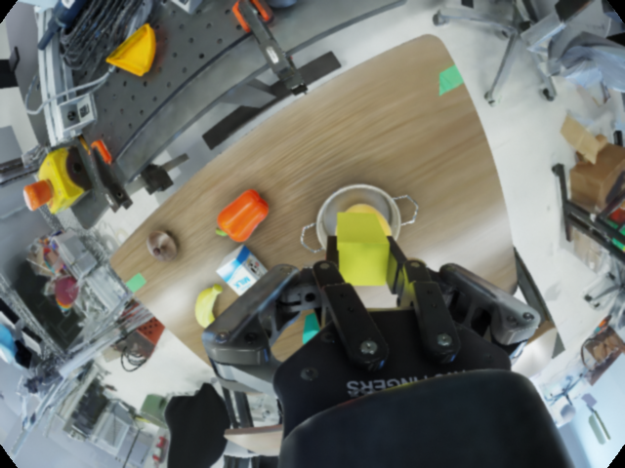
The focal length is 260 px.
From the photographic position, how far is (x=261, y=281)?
4.38 inches

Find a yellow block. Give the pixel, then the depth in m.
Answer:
[354,242], 0.145 m

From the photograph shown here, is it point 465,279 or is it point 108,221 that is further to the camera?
point 108,221

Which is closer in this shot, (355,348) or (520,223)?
(355,348)

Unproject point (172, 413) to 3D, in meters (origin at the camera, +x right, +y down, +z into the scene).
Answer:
(-0.833, 1.070, 1.122)

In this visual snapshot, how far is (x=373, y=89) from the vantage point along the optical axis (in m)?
0.255

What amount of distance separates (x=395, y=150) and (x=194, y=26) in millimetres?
274

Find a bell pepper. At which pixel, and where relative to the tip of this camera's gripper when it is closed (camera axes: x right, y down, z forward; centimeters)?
[249, 211], offset (-10.2, -3.6, 11.5)

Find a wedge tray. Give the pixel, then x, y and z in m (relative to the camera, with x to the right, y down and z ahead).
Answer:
(137, 56), at (-0.210, -0.213, 0.208)

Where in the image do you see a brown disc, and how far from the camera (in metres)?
(169,251), 0.341 metres

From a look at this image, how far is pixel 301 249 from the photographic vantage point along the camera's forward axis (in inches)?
13.64

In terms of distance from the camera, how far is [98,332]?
2.749ft

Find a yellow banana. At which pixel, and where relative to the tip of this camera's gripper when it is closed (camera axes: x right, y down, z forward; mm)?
(205,316), offset (-202, 122, 206)

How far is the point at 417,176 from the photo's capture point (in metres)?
0.295

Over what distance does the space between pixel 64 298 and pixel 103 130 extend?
1414mm

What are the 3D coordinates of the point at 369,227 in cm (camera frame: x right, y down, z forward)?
(3.8, -0.4, 16.8)

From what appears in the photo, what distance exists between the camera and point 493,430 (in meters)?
0.026

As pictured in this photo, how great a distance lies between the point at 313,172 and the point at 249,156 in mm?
80

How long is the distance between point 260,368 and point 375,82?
11.41 inches

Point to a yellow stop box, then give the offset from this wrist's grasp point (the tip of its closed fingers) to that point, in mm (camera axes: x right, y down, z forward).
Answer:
(62, 182), offset (-385, -82, 69)

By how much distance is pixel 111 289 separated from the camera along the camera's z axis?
1.051 metres

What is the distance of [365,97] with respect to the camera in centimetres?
25.9
